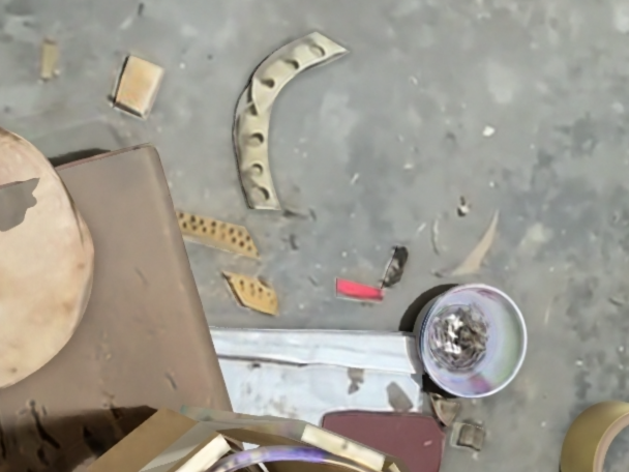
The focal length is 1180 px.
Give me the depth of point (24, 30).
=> Approximately 86.4 centimetres
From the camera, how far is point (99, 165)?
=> Approximately 79.3 centimetres
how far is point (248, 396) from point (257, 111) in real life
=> Approximately 22.1 centimetres
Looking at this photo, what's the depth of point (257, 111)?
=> Approximately 91.7 centimetres
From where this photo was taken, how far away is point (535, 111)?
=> Approximately 100.4 centimetres
